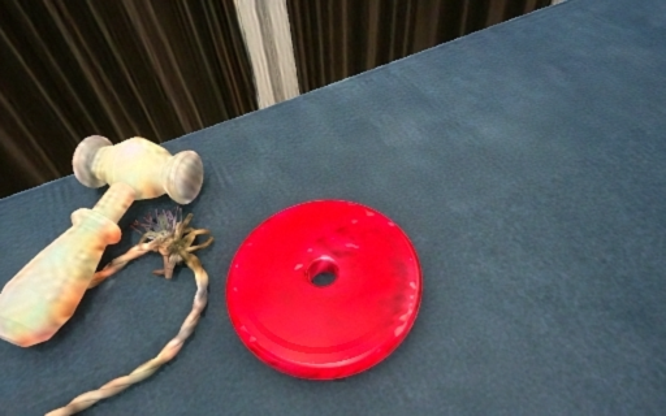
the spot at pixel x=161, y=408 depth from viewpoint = 18 centimeters.
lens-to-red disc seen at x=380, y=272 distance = 20 centimeters.
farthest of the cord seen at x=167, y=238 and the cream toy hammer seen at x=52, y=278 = The cord.
